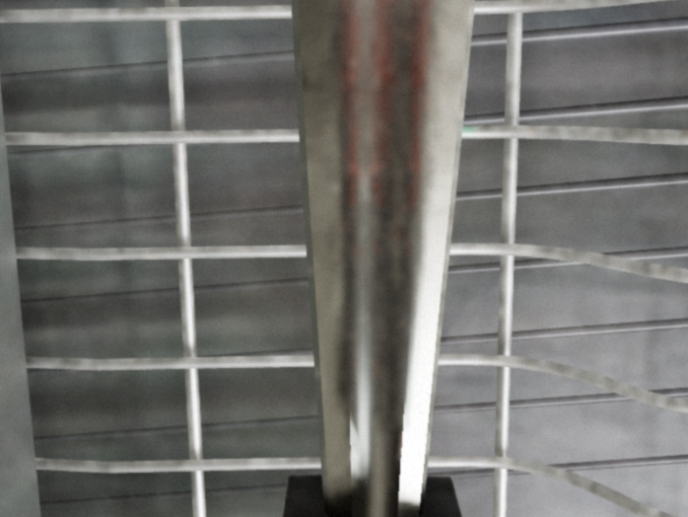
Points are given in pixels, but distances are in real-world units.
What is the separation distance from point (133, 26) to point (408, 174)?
7.04 inches

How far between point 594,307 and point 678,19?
0.307 ft

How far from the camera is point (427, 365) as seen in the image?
0.07 meters

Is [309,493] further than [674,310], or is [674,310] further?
[674,310]

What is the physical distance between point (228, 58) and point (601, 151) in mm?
121

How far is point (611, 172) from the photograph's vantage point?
23.2cm

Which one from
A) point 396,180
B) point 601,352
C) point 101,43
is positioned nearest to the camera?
point 396,180

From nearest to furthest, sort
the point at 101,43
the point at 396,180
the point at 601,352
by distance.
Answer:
1. the point at 396,180
2. the point at 101,43
3. the point at 601,352

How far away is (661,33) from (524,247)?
9.0 cm

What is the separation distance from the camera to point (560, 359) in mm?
246

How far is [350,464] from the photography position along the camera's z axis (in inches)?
3.01

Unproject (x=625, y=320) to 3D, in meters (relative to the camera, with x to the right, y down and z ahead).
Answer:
(0.093, 0.020, 0.243)

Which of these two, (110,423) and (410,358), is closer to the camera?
(410,358)

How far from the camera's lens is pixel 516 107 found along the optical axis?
187mm

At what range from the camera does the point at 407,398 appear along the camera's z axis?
0.07m

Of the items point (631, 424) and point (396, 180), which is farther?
point (631, 424)

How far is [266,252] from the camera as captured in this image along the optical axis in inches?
7.60

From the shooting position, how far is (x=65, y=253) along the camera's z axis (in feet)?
0.64

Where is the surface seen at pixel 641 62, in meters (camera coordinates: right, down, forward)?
(0.092, -0.061, 0.225)

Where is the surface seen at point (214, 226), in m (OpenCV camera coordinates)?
(-0.042, -0.010, 0.235)

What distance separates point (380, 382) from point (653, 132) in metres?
0.12

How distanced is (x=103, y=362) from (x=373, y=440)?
142 millimetres

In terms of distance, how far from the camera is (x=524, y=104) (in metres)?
0.23
